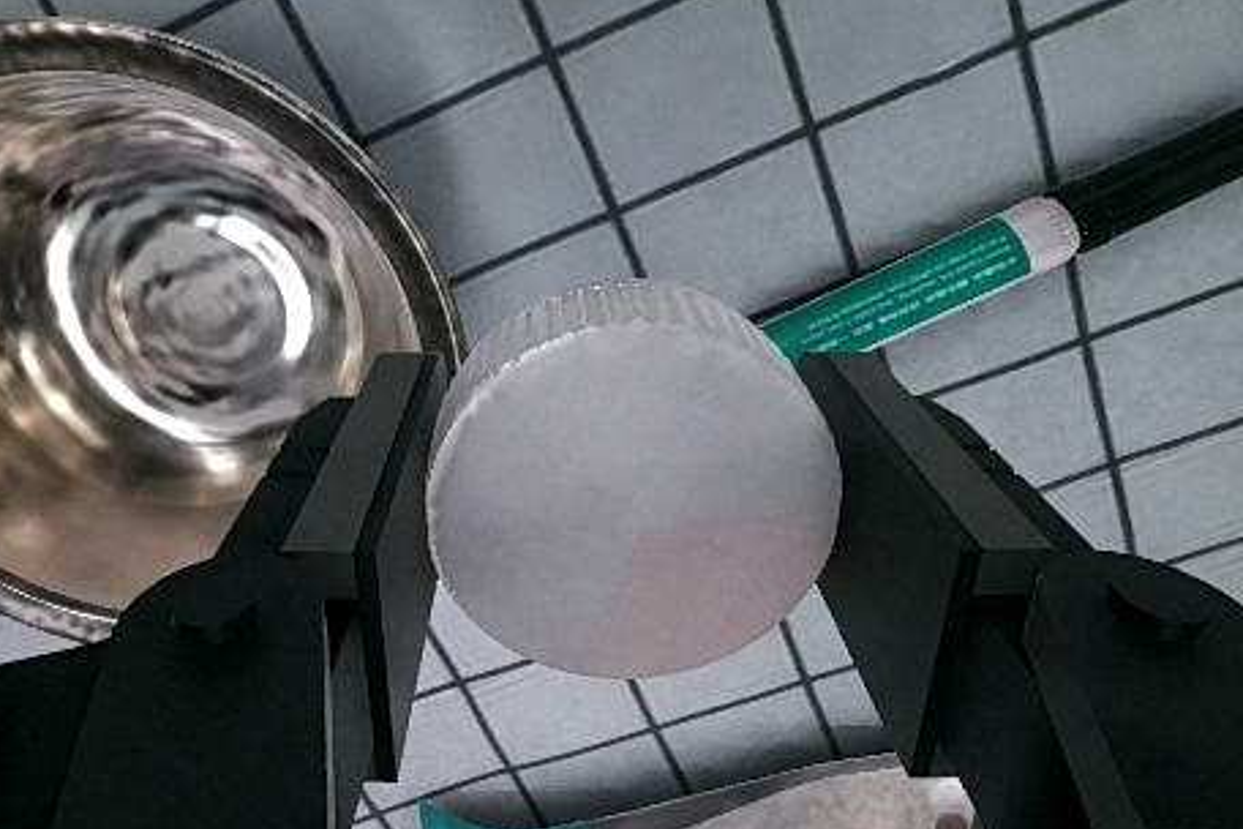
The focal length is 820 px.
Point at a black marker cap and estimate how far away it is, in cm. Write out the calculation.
Position in the image: (1206, 154)
Edges: (1141, 150), (1167, 212)
Span in the image = √((1167 - 1141)² + (212 - 150)²) = 67 px
Physical span ≈ 1.5 cm
Depth = focal length × physical span / span in the image = 820 × 1.5 / 67 = 18.4 cm
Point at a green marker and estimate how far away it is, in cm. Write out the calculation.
Position in the image: (1053, 233)
Edges: (908, 256), (937, 320)
Span in the image = √((937 - 908)² + (320 - 256)²) = 70 px
Physical span ≈ 1.6 cm
Depth = focal length × physical span / span in the image = 820 × 1.6 / 70 = 18.7 cm
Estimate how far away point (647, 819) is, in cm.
24.1
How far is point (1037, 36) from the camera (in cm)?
17.7
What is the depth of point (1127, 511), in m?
0.220
